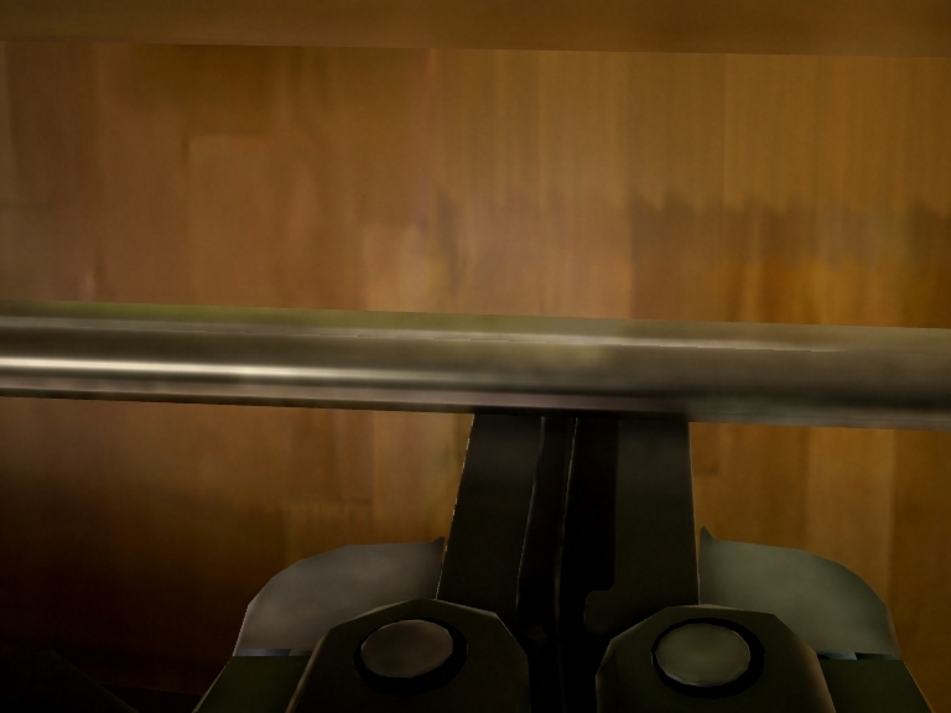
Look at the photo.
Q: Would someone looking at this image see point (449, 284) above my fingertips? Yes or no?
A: Yes.
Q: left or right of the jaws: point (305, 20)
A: Left, as far as I can tell.
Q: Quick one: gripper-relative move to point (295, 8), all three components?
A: The move is 22 mm to the left, 34 mm up and 8 mm forward.
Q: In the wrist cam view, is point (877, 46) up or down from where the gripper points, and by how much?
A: You need 19 mm up.
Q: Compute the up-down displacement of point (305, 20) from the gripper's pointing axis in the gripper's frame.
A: Move 29 mm up.
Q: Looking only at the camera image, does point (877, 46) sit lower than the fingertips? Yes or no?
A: No.
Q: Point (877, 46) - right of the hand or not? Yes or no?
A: yes
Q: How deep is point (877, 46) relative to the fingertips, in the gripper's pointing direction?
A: Approximately 56 mm.
